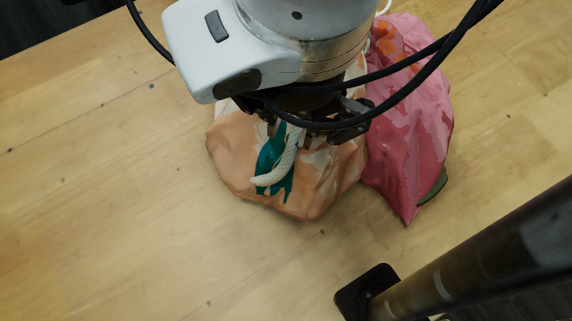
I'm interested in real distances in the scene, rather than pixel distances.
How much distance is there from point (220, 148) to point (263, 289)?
0.17m

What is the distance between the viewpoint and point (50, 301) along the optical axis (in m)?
0.52

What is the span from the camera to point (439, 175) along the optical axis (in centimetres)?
54.8

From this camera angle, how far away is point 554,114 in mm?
612

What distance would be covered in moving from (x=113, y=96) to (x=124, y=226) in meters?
0.19

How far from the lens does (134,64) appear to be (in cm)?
64.3

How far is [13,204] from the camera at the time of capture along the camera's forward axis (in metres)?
0.56

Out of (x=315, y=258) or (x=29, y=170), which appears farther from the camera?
(x=29, y=170)

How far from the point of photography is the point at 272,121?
444 millimetres

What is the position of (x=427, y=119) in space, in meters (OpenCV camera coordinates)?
(0.157, -0.046, 0.507)

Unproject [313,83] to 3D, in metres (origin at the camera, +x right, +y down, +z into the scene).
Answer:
(0.018, -0.052, 0.306)

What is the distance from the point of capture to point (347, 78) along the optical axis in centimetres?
50.8

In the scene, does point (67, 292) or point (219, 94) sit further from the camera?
point (67, 292)

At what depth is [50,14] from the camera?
4.776 ft

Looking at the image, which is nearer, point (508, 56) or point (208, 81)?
point (208, 81)

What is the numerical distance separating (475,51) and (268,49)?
49.2cm

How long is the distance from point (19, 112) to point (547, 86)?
71.6 cm
